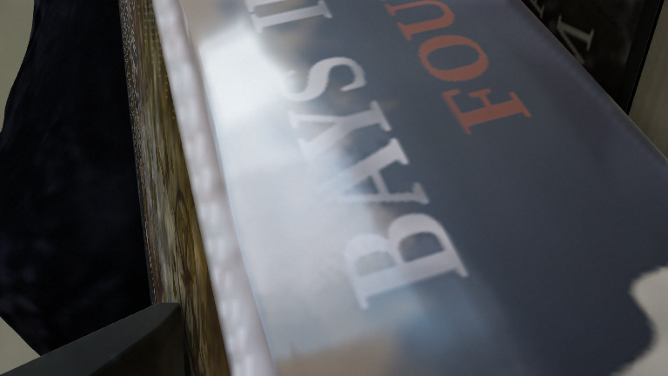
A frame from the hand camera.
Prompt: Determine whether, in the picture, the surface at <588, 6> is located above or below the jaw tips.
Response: above

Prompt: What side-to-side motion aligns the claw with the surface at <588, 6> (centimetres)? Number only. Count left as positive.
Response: -2.3

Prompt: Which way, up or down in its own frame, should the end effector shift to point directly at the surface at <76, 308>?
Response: down

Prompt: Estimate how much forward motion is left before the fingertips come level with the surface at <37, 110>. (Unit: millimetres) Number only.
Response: 232

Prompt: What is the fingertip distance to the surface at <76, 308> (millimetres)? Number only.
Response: 204

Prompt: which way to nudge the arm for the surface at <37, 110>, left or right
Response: left

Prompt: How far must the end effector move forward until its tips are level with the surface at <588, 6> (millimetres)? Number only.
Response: 6

